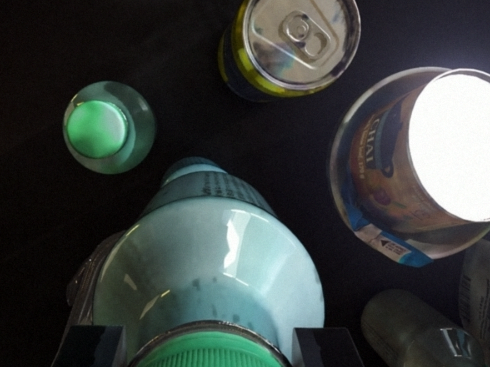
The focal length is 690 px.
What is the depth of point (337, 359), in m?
0.084
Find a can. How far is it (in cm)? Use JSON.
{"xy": [279, 21], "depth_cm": 31.2}
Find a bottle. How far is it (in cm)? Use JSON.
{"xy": [415, 354], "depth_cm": 38.8}
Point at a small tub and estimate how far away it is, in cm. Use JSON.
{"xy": [399, 184], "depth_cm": 37.7}
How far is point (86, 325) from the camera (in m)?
0.092
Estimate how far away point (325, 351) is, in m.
0.086
